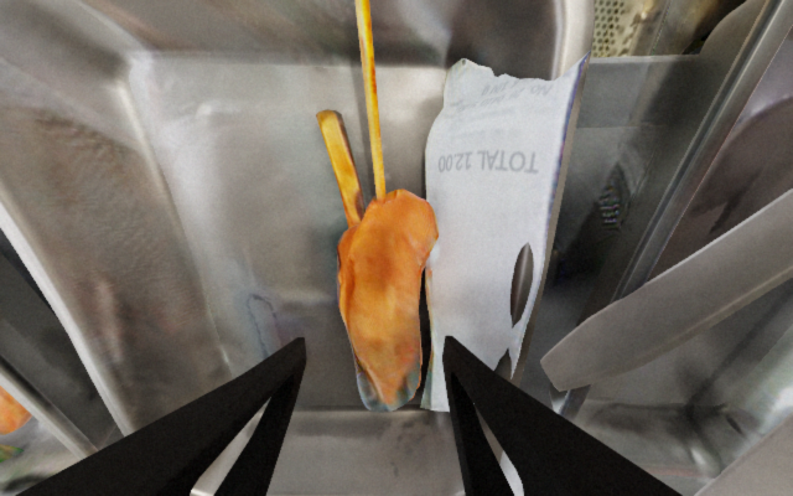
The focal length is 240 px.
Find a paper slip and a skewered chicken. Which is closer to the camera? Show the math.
Paper slip: at (506, 163), depth: about 8.4 cm
Skewered chicken: at (398, 254), depth: about 11.7 cm
Depths: 8.4 < 11.7
Closer to the camera: paper slip
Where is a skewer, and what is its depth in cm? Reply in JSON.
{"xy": [363, 15], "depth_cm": 6.9}
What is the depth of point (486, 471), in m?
0.077
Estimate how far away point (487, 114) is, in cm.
8.6
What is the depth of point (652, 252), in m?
0.106
